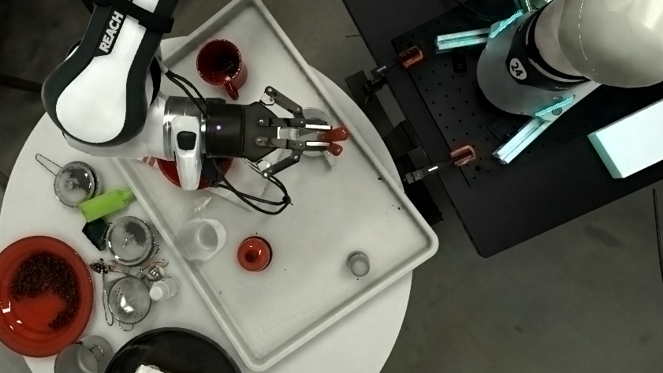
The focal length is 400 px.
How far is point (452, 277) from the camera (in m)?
1.454
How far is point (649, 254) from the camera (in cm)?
137.2
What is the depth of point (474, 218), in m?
0.712
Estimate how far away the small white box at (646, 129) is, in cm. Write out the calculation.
Real size ≈ 8.8 cm
Edges: (637, 110), (661, 160)
Apparent size = √((661 - 637)² + (160 - 110)²) = 55 px
Distance from the camera = focal length × real size / apparent size = 400 × 8.8 / 55 = 64.0 cm
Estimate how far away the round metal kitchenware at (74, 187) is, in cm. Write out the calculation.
Real size ≈ 9.4 cm
Edges: (74, 163), (74, 207)
Apparent size = 207 - 163 = 44 px
Distance from the camera = focal length × real size / apparent size = 400 × 9.4 / 44 = 85.5 cm
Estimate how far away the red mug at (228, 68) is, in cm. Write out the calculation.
Real size ≈ 11.0 cm
Edges: (200, 49), (245, 80)
Apparent size = √((245 - 200)² + (80 - 49)²) = 55 px
Distance from the camera = focal length × real size / apparent size = 400 × 11.0 / 55 = 80.0 cm
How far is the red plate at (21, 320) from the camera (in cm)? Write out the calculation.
Real size ≈ 25.8 cm
Edges: (38, 235), (38, 358)
Apparent size = 358 - 235 = 123 px
Distance from the camera = focal length × real size / apparent size = 400 × 25.8 / 123 = 83.9 cm
